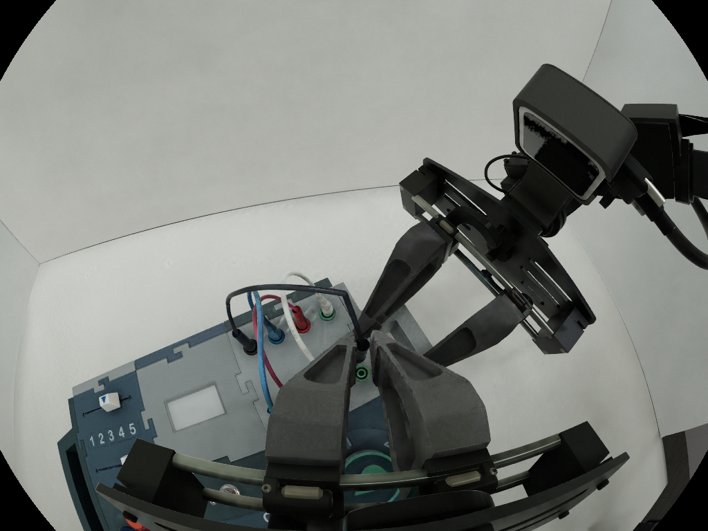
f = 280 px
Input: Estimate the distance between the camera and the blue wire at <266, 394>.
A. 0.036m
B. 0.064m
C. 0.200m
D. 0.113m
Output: D
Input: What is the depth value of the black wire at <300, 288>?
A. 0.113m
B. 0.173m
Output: A
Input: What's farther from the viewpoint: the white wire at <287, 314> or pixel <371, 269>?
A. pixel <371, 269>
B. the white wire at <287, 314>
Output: A
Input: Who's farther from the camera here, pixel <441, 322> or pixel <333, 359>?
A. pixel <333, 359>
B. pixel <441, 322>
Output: B
